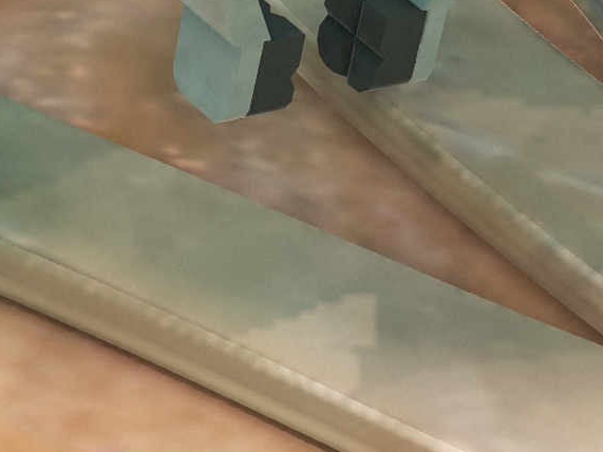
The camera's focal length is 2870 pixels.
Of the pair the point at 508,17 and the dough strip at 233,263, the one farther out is the point at 508,17.
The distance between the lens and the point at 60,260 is 48.1 cm.
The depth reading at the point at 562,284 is 51.5 cm.
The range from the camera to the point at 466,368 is 47.3 cm.
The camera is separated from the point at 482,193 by 52.8 cm.
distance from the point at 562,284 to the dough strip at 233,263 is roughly 6.4 cm
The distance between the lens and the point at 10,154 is 50.6 cm.
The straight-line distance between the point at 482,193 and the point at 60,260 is 8.8 cm.
